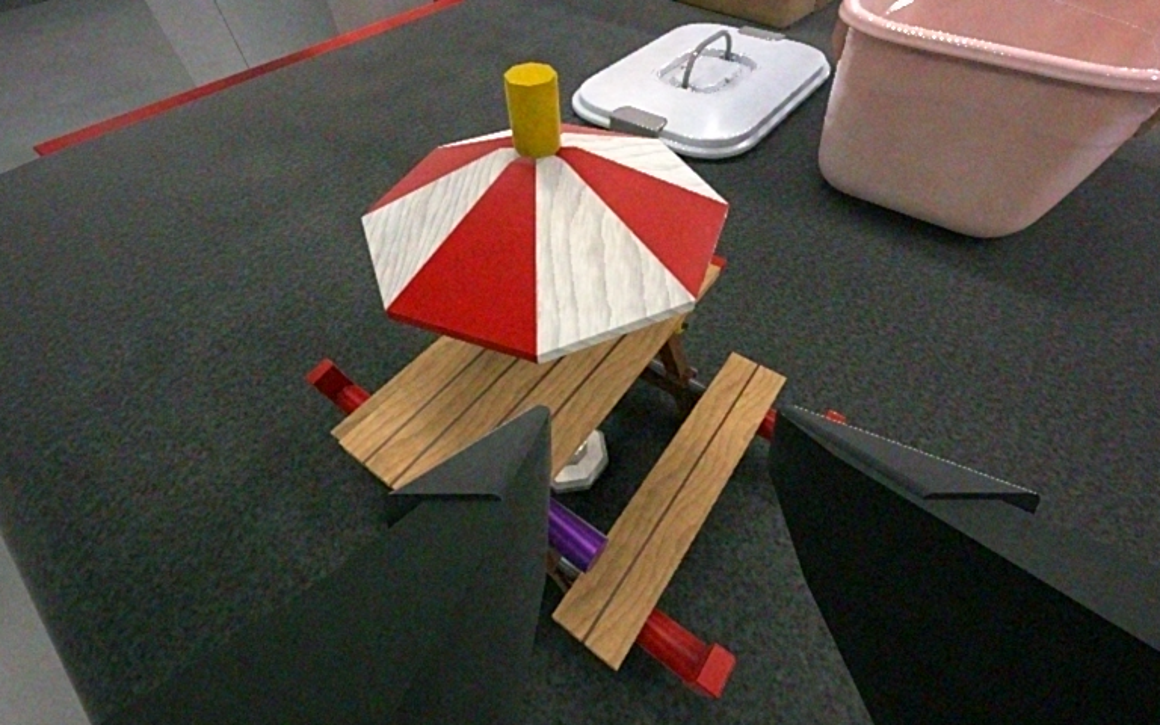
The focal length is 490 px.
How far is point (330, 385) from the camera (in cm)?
26.5
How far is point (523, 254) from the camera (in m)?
0.131
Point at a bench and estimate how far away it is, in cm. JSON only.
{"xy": [675, 512], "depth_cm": 21.7}
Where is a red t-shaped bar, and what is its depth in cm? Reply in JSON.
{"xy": [680, 644], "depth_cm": 19.2}
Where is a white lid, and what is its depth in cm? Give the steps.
Location: (737, 95)
Edge pixels: (583, 84), (807, 96)
Span in the image = √((807 - 583)² + (96 - 84)²) = 224 px
Physical span ≈ 26.1 cm
Distance = focal length · physical span / span in the image = 490 · 26.1 / 224 = 57.1 cm
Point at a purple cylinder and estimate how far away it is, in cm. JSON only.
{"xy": [576, 532], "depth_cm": 17.5}
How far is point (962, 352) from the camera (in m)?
0.343
